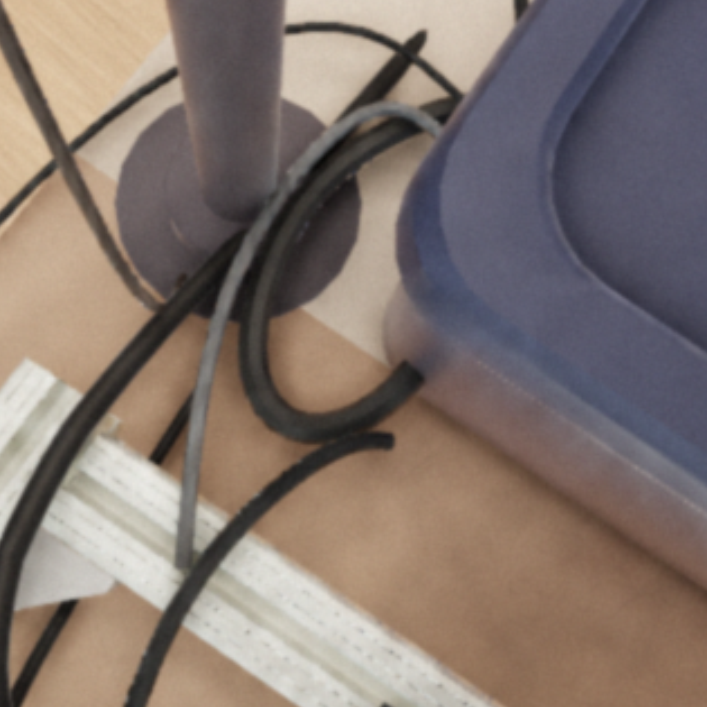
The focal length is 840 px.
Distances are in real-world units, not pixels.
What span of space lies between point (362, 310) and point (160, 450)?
0.10 meters

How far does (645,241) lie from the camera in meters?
0.20

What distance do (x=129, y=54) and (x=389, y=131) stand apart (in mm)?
911

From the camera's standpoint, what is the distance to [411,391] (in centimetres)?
31.5

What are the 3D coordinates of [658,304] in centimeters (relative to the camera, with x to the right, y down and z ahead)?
(7.2, -1.2, 20.1)

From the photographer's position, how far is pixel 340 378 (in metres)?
0.35

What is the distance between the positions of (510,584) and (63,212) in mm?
239

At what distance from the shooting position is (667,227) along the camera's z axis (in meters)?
0.20

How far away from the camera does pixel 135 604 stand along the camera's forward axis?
0.33 m

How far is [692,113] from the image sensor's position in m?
0.21

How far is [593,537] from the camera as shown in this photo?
35.0 cm

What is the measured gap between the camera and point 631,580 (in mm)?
349

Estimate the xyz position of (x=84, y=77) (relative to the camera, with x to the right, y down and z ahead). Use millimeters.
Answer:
(-365, -374, 1125)

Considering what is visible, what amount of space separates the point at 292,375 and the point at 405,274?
15.4cm

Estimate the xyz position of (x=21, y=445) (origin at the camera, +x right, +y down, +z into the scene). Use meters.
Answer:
(-0.121, 0.033, 0.306)

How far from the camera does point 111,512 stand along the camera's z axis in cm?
30.6
